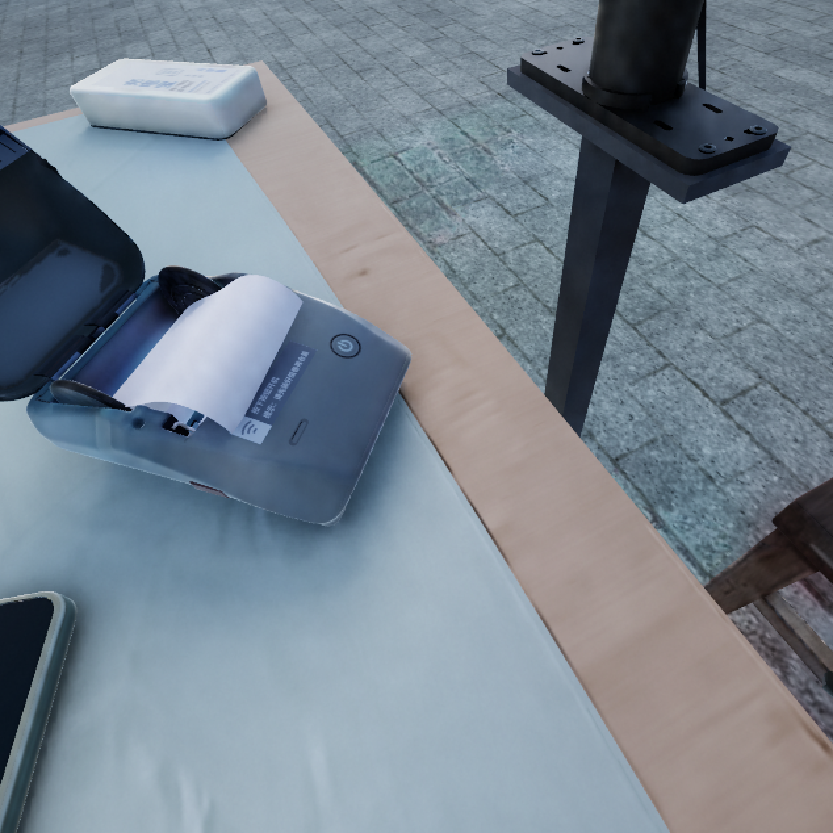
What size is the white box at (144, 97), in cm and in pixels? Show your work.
True size ≈ 15.2 cm
Endpoints: (70, 93), (266, 105)
Apparent size = √((266 - 70)² + (105 - 93)²) = 196 px
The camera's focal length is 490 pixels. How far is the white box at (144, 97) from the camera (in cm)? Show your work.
Depth = focal length × true size / apparent size = 490 × 15.2 / 196 = 38.0 cm
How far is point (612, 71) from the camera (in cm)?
31.7
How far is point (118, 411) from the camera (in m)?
0.16
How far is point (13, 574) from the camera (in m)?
0.18
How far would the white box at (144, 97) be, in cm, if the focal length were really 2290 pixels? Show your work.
Depth = focal length × true size / apparent size = 2290 × 15.2 / 196 = 177.6 cm
